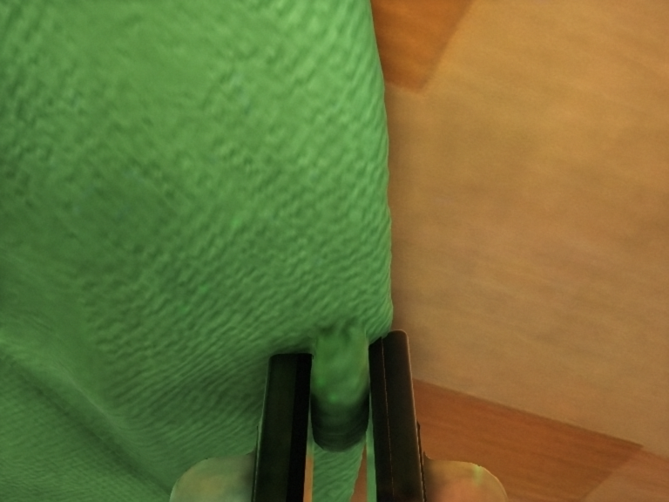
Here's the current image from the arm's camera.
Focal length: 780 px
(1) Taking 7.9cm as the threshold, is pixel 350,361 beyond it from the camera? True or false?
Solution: true
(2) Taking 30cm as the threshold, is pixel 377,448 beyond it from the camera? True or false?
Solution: false
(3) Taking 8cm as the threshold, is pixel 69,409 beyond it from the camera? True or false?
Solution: true
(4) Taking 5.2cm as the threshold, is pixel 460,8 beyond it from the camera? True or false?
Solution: true
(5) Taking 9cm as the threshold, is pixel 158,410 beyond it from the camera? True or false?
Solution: true
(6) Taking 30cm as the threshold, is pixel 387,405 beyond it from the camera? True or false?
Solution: false
